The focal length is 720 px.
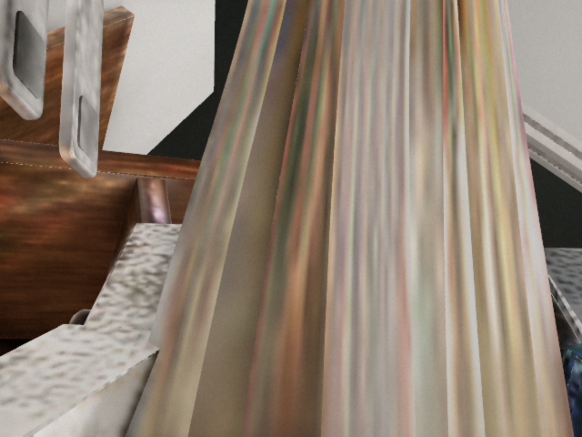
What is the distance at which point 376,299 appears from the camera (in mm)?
39

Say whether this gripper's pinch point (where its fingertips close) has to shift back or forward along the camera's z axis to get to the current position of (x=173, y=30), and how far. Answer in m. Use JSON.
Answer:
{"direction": "forward", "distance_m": 0.451}

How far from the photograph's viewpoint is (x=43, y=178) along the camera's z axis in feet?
1.07

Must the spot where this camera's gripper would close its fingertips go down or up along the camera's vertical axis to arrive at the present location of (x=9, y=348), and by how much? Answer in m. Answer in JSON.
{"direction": "down", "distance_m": 0.068}

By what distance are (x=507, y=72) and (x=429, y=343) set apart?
0.02 meters

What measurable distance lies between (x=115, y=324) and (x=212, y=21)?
0.54 metres

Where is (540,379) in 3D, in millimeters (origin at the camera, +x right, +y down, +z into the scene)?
(13, 8, 38)

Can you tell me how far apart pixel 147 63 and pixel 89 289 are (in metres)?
0.19

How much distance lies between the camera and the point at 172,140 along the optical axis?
0.77 metres

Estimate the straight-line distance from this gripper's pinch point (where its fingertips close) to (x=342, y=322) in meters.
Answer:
0.03

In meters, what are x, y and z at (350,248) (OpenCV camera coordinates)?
(0.003, 0.002, 0.040)

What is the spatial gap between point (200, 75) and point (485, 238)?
0.58 m

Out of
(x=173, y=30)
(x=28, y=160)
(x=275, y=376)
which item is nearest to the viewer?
(x=275, y=376)

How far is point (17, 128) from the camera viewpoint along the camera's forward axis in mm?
410

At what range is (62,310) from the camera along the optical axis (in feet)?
1.32

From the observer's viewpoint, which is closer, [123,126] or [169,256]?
[169,256]

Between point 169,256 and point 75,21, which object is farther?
point 75,21

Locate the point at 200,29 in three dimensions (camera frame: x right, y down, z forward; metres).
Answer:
(-0.069, -0.144, 0.550)

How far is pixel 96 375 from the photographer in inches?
1.52

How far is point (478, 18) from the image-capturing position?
4.5cm

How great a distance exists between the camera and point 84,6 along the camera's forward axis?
8.30 inches

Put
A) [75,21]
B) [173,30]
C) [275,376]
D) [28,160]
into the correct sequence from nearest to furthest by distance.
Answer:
[275,376] < [75,21] < [28,160] < [173,30]

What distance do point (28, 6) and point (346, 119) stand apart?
146 millimetres

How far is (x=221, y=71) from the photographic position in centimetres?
81.3

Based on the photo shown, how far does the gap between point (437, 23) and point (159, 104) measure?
54.5cm

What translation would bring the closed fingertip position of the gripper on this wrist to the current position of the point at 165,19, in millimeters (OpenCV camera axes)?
(-91, -145, 433)

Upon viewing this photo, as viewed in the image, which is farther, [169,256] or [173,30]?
[173,30]
